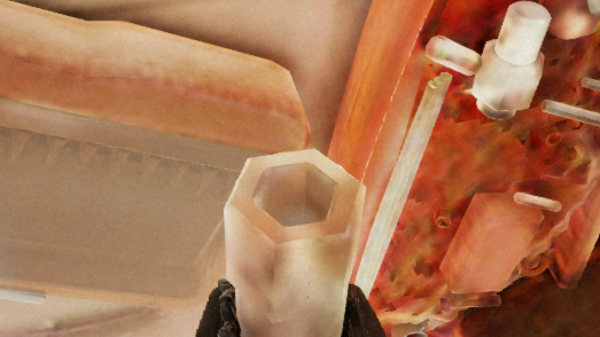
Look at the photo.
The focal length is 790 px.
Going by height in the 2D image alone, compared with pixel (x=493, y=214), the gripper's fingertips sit lower.
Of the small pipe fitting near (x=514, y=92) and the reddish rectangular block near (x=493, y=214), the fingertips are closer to the small pipe fitting.
